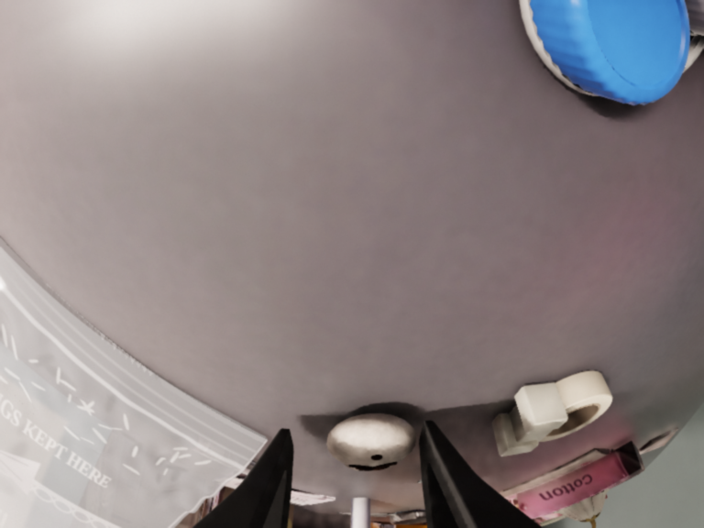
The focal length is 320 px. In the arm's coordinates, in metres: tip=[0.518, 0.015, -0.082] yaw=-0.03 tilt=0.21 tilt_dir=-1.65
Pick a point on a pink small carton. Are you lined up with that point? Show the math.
Pink small carton: pixel (625, 466)
Going straight down, the gripper lands at: (356, 420)
Gap right in the image ≈ 0.230 m
Gap up in the image ≈ -0.121 m
Image right, in the arm's axes = (cos(yaw), sin(yaw)) = (cos(-0.03), sin(-0.03)) = (1.000, -0.030)
Image up, in the arm's axes = (-sin(yaw), cos(yaw)) = (0.030, 1.000)
Move = gap right × image right + gap up × image up = 0.230 × (1.000, -0.030) + (-0.121) × (0.030, 1.000) = (0.226, -0.128) m
Goal = tip + move = (0.518, 0.015) + (0.226, -0.128) = (0.744, -0.113) m
Distance to move = √(0.226² + (-0.128)²) = 0.260 m
Lined up (within 0.02 m)? 0.260 ≥ 0.02, so no
